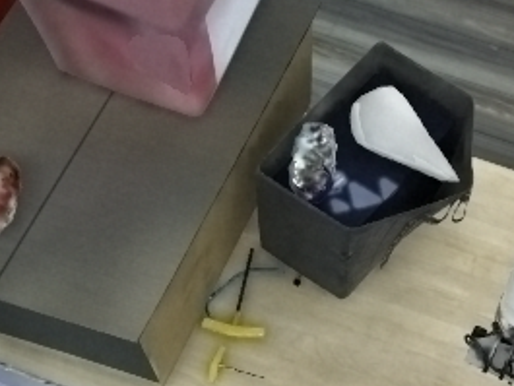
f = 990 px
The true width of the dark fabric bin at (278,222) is 0.3 metres.
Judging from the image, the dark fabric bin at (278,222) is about 0.5 metres long.
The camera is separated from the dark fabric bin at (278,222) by 1.9 metres.
